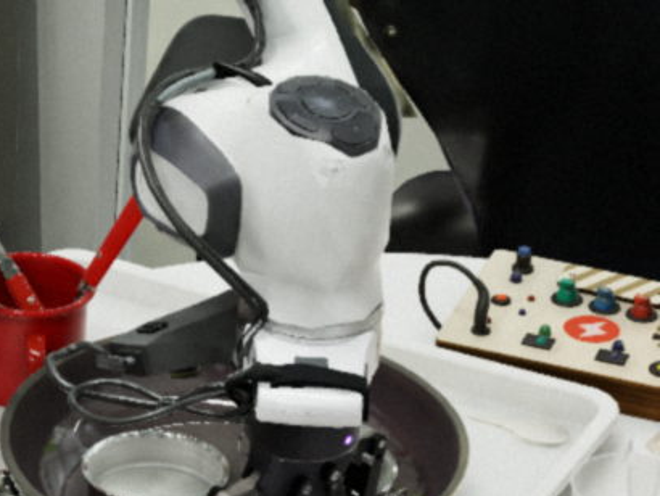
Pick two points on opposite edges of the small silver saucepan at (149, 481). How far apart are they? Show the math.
Actual size: about 9.3 cm
Endpoints: (86, 481), (226, 481)
Size in pixels = 226 - 86 = 140 px
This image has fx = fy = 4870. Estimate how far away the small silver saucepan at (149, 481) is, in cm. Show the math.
Distance = focal length * actual size / size in pixels = 4870 * 9.3 / 140 = 323.5 cm
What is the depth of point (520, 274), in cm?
350.0
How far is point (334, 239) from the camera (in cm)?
289.5
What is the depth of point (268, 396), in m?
2.90
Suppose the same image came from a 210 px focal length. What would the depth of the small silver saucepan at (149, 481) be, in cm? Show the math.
Distance = focal length * actual size / size in pixels = 210 * 9.3 / 140 = 14.0 cm
